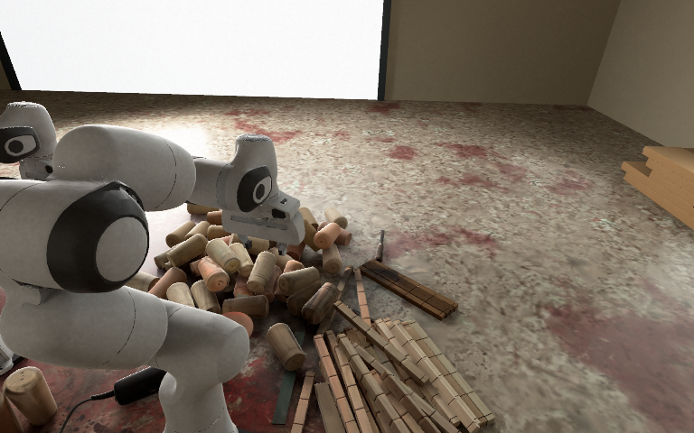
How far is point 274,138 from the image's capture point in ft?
8.483

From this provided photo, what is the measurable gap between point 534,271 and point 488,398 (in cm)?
60.7

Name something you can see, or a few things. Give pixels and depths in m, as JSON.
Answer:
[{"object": "angle grinder", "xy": [140, 390], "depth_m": 0.948}, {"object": "dark green flat strip", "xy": [281, 409], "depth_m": 0.961}, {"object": "grooved stick", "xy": [439, 401], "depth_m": 0.948}]

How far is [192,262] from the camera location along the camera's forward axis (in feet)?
4.541

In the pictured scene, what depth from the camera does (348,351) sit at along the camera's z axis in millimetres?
1045

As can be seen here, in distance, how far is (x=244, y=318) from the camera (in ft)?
3.498

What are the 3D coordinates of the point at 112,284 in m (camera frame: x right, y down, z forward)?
(-0.237, 0.069, 0.409)

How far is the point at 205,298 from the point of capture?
1205 mm

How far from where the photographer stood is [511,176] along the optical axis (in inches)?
85.62

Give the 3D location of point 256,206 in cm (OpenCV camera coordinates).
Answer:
(-17.9, -2.1, 80.0)

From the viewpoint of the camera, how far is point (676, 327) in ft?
4.055

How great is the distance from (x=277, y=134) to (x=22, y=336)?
2.326 metres

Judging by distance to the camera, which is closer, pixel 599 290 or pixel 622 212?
pixel 599 290

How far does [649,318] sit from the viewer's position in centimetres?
126.3

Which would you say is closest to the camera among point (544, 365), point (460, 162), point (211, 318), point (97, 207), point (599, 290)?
point (97, 207)

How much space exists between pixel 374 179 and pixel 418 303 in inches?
37.60

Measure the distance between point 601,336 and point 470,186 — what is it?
1009 millimetres

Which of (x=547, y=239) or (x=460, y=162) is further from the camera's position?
(x=460, y=162)
